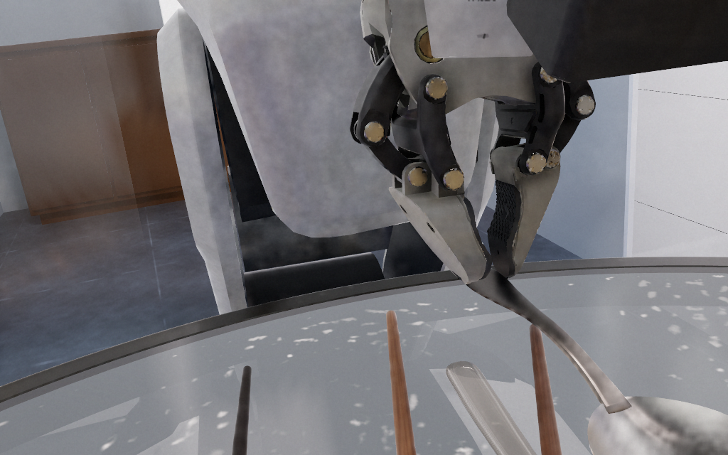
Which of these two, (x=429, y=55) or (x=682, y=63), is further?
(x=429, y=55)

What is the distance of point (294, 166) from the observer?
384 millimetres

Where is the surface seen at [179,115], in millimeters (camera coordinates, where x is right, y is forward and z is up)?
(-119, 409, 72)

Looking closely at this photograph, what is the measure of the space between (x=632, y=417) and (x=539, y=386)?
6.1 centimetres

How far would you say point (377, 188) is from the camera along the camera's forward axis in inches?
15.85

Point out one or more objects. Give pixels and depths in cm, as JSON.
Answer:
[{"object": "black chopstick", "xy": [239, 429], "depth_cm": 22.7}, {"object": "clear grey plastic spoon", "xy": [511, 436], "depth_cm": 20.4}, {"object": "brown wooden chopstick", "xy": [538, 366], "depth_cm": 24.8}]

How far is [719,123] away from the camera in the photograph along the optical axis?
56.88 inches

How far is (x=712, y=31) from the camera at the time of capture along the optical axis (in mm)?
141

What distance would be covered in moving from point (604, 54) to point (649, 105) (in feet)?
5.52

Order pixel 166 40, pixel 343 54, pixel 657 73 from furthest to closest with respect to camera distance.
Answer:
pixel 657 73 → pixel 166 40 → pixel 343 54

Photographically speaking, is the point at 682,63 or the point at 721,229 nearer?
the point at 682,63

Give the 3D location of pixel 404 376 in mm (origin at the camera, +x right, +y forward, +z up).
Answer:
(16, 253, -59)

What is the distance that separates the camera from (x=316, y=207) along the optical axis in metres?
0.40

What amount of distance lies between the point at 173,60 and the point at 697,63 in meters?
0.34

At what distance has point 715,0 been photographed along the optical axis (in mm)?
134

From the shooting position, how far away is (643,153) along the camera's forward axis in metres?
1.70

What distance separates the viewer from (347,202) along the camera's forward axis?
0.40 meters

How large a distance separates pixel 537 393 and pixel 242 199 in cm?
26.3
